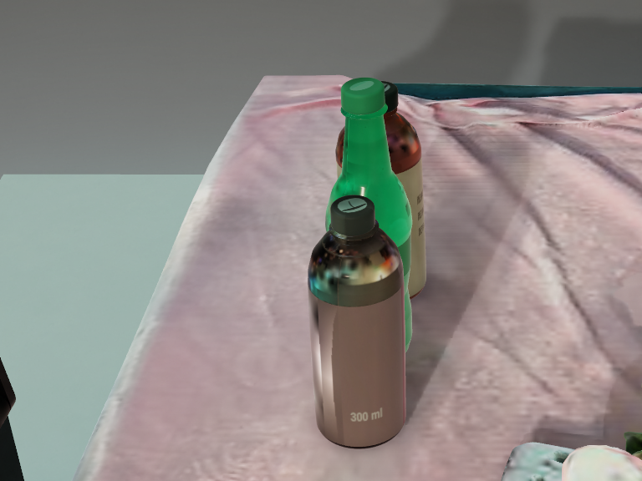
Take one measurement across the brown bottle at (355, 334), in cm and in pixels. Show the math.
True span ≈ 6.5 cm
Endpoints: (310, 336), (405, 333)
Span in the image = sqrt((405 - 310)^2 + (336 - 333)^2) = 95 px
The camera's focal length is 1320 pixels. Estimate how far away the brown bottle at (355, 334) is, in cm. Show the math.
Depth = focal length * true span / span in the image = 1320 * 6.5 / 95 = 90.3 cm
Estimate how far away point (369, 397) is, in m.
0.904
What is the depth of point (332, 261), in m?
0.855
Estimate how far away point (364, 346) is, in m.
0.879
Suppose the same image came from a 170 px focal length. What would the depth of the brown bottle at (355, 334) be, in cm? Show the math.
Depth = focal length * true span / span in the image = 170 * 6.5 / 95 = 11.6 cm
